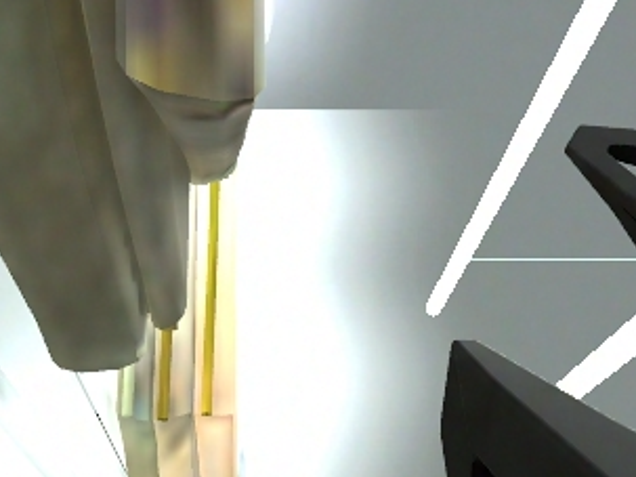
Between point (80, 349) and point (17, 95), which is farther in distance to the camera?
point (80, 349)

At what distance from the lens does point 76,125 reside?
288 millimetres

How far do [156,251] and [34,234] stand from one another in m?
0.075

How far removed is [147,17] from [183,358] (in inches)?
20.93

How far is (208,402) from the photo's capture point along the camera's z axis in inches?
26.47

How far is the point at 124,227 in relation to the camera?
15.42 inches

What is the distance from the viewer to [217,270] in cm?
73.1

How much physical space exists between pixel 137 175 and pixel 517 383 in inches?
10.89

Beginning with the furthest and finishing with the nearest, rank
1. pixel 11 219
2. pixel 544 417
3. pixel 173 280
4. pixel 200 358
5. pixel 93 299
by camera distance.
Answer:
pixel 200 358
pixel 173 280
pixel 93 299
pixel 11 219
pixel 544 417

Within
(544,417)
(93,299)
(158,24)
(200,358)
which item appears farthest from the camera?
(200,358)

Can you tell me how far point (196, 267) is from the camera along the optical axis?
756mm

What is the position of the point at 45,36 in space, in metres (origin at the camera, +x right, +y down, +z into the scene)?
(-0.075, -0.055, 0.247)

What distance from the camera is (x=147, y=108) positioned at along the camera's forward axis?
0.321 m

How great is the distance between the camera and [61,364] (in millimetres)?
478

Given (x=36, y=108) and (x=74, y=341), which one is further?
(x=74, y=341)

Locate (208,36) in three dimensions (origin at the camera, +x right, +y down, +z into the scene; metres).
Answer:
(-0.022, -0.041, 0.185)

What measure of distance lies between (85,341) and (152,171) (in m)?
0.129

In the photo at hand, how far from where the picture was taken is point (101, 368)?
18.87 inches

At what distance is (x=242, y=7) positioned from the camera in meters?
0.188

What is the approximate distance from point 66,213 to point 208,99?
16.0 centimetres

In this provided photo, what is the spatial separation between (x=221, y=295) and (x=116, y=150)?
39.8cm

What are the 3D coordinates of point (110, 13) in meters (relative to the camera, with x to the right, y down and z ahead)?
(-0.061, -0.066, 0.268)

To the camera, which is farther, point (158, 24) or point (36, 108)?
point (36, 108)
